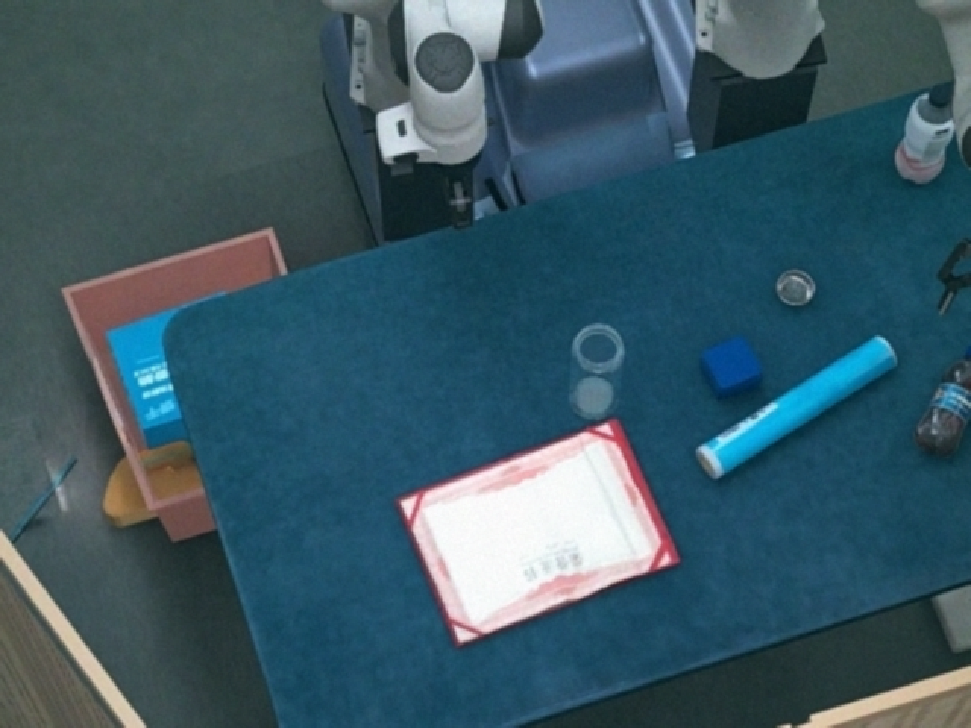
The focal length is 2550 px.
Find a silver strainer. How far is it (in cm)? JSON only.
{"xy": [789, 284], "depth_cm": 350.5}
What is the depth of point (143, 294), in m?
4.158
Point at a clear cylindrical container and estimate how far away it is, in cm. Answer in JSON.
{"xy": [595, 342], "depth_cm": 333.0}
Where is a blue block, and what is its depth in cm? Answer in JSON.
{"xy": [739, 375], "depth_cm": 339.0}
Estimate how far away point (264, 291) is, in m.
3.505
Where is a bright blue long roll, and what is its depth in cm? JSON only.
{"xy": [713, 455], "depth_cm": 335.6}
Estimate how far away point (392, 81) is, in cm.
351.6
